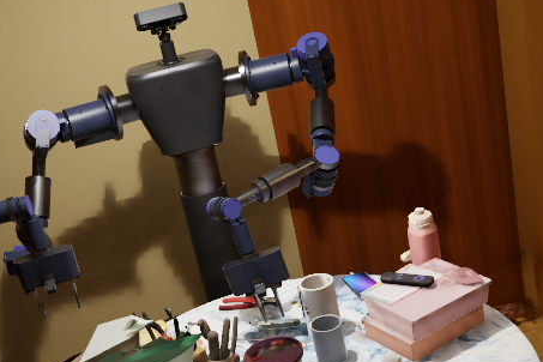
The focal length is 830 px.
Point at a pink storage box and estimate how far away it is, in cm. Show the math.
Pixel: (429, 312)
Opposite edges: (376, 320), (487, 295)
Size in the image = √((487 - 376)² + (320 - 295)²) = 114 px
Real size ≈ 28.2 cm
Depth = focal length × real size / size in the image = 830 × 28.2 / 114 = 205.3 cm
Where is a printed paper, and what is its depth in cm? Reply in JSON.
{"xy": [384, 295], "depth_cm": 210.1}
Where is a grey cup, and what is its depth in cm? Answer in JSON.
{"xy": [323, 326], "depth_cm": 212.2}
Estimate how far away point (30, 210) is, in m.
2.185
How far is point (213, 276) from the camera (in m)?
2.767
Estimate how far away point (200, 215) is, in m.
2.682
